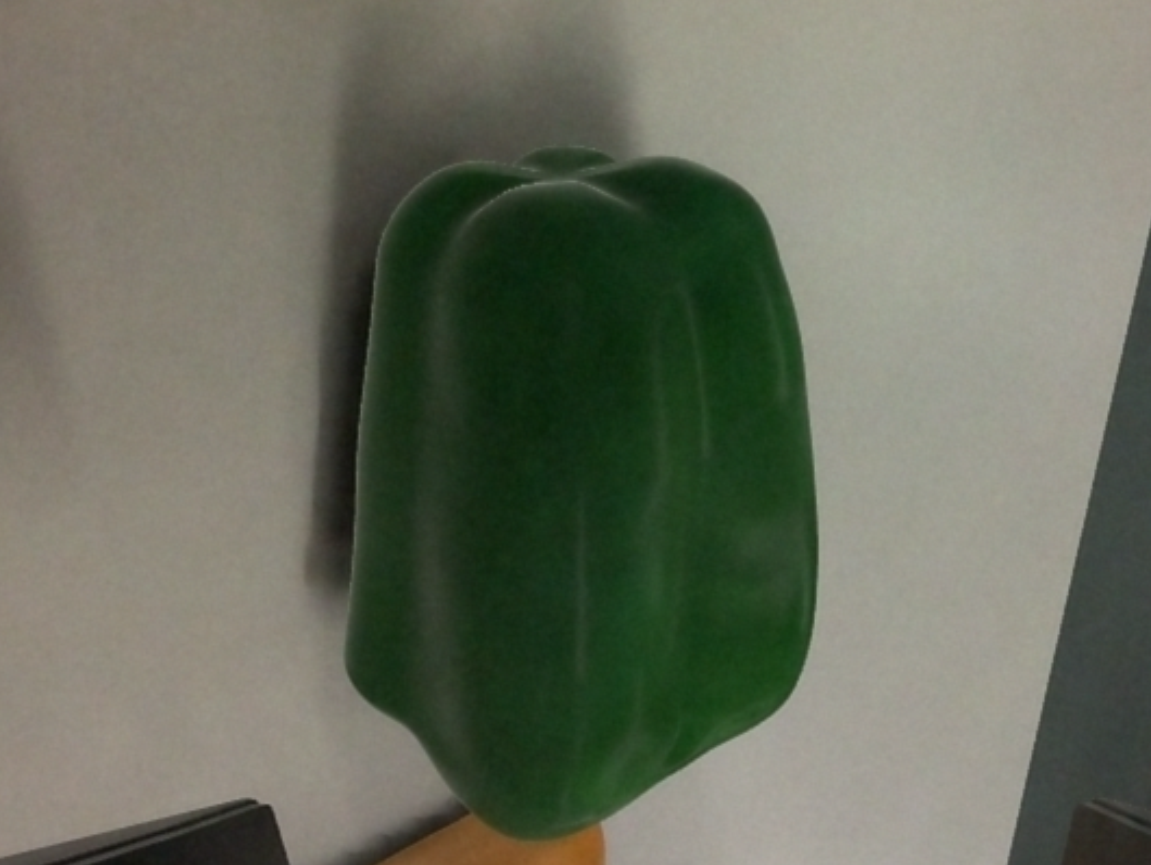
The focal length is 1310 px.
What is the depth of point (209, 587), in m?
0.20
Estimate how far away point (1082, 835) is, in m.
0.12
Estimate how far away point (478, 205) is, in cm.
17.1
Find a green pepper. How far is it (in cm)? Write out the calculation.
Location: (643, 409)
Endpoints: (565, 836), (612, 156)
Apparent size = √((612 - 565)² + (836 - 156)²) = 682 px
True size ≈ 9.2 cm
Distance = focal length · true size / apparent size = 1310 · 9.2 / 682 = 17.7 cm
